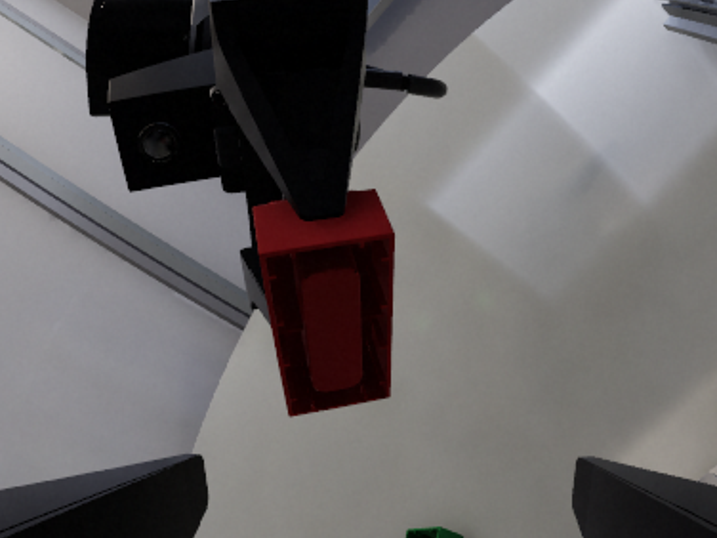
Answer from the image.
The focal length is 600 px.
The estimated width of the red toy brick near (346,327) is 0.031 m.
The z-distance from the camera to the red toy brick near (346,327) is 0.155 m.
